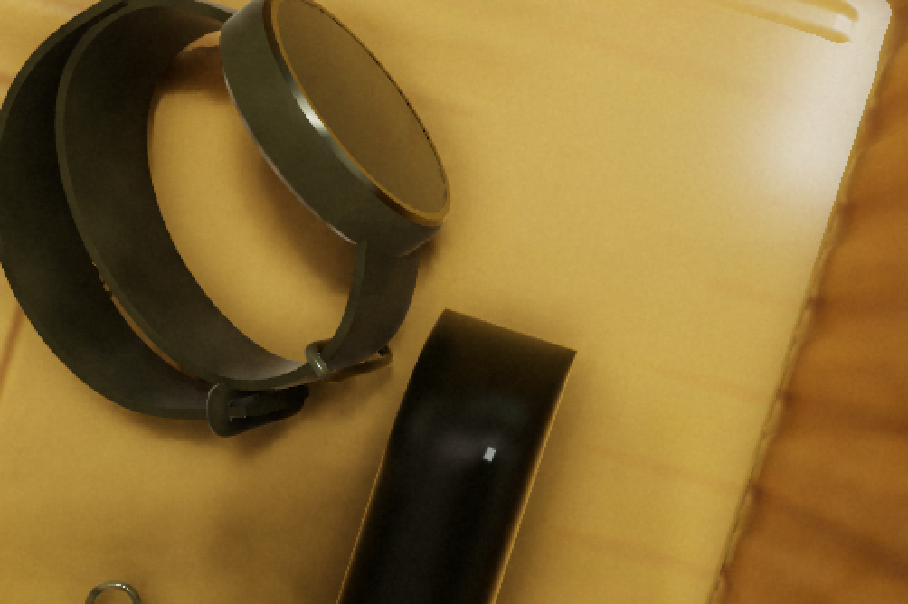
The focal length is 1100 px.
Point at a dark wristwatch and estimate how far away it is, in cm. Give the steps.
Pixel: (69, 174)
Edge pixels: (18, 300), (406, 98)
Apparent span = √((406 − 18)² + (300 − 98)²) = 437 px
Actual span ≈ 6.5 cm
Depth = focal length × actual span / apparent span = 1100 × 6.5 / 437 = 16.4 cm
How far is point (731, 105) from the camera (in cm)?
17.4
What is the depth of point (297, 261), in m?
0.178
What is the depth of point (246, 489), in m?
0.179
